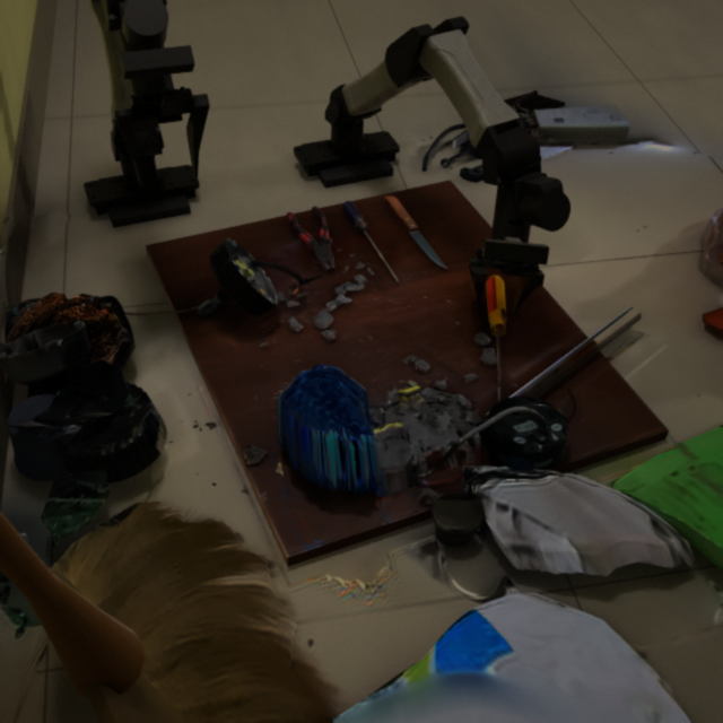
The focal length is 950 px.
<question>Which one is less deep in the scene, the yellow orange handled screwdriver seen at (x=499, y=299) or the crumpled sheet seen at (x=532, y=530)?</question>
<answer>The crumpled sheet</answer>
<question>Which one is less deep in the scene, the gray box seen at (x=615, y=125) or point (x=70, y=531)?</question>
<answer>Point (x=70, y=531)</answer>
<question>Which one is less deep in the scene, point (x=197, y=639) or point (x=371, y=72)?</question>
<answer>Point (x=197, y=639)</answer>
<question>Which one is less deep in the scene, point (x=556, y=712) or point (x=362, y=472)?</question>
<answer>Point (x=556, y=712)</answer>
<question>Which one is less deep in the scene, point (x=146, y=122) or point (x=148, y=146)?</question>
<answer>Point (x=146, y=122)</answer>
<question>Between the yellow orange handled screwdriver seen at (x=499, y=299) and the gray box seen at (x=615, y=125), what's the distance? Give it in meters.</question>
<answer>0.65 m</answer>
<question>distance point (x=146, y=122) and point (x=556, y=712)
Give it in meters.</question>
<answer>0.92 m</answer>
